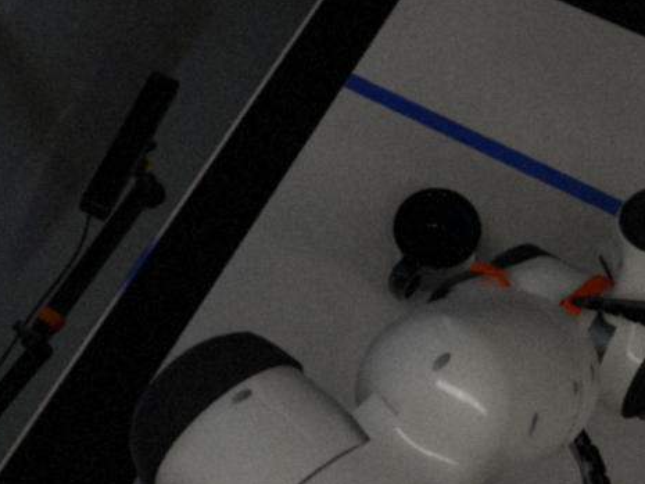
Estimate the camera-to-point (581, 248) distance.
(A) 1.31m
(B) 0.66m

A

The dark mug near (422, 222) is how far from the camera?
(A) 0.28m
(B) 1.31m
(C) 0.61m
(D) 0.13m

B

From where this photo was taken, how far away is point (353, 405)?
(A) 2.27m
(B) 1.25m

B

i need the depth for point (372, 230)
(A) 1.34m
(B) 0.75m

A

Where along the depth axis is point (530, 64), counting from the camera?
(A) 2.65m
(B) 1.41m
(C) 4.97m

B

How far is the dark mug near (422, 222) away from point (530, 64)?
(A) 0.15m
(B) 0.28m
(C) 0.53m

B

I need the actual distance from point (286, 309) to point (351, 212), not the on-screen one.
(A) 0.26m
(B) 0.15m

B

